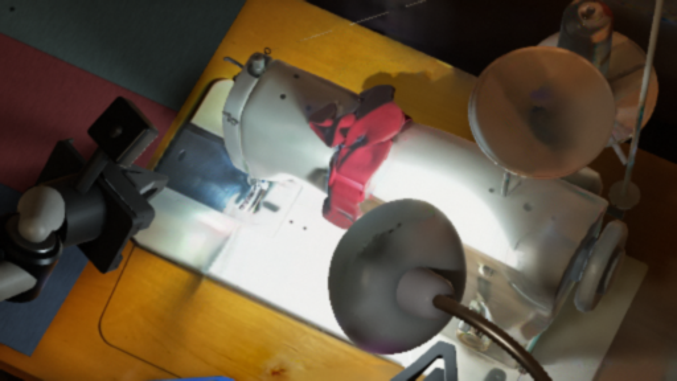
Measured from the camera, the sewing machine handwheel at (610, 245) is 209cm away.
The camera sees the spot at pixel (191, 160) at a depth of 234cm.
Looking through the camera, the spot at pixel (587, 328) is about 227cm away.
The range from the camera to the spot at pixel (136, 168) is 224cm.
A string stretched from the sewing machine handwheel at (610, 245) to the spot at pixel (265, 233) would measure 35cm.
